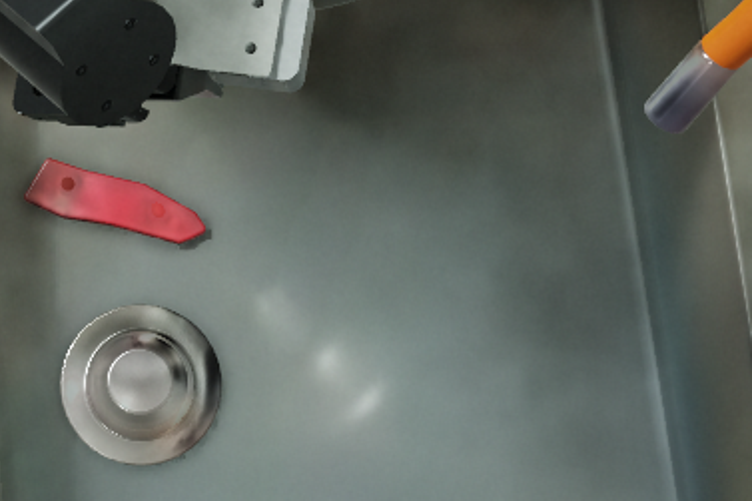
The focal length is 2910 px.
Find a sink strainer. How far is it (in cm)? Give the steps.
Pixel: (166, 390)
Endpoints: (140, 303), (140, 464)
Size in pixels = 464 − 303 = 161 px
Real size ≈ 8.6 cm
Distance = focal length × real size / size in pixels = 2910 × 8.6 / 161 = 155.4 cm
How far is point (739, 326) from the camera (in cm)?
144.1
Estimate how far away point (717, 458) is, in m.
1.478
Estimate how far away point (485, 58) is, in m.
1.589
